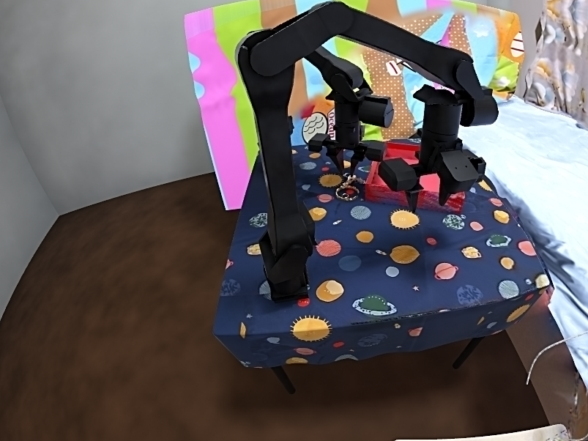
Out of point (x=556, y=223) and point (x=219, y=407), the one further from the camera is point (x=219, y=407).
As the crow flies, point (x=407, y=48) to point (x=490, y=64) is 108.1 cm.
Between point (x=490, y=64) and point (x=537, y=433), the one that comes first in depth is point (x=537, y=433).
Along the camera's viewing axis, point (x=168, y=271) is 133.0 cm out.
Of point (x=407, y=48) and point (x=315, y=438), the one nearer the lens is point (x=407, y=48).
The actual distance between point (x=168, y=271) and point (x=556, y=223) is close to 154.1 cm.
